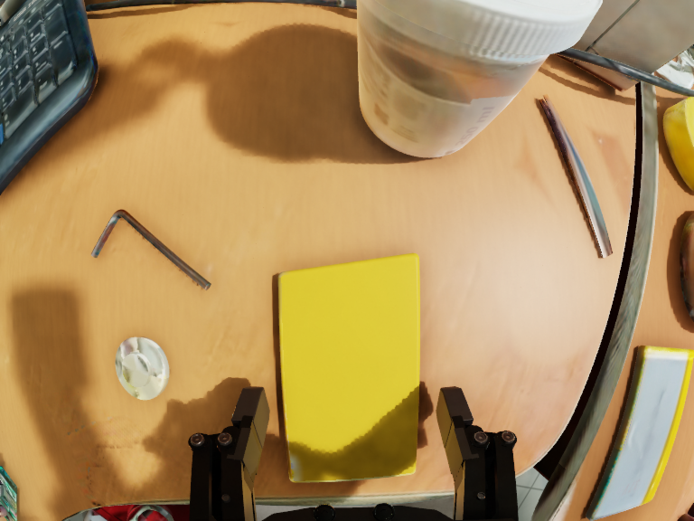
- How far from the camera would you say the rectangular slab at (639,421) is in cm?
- 11.7 centimeters
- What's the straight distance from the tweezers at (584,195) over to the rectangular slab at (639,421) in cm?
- 12.5 centimeters
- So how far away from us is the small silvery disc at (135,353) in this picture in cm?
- 13.5 centimeters
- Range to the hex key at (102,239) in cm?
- 14.4 centimeters
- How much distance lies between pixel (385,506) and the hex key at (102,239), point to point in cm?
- 17.2 centimeters
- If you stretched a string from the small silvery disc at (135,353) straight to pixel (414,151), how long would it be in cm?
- 15.9 centimeters
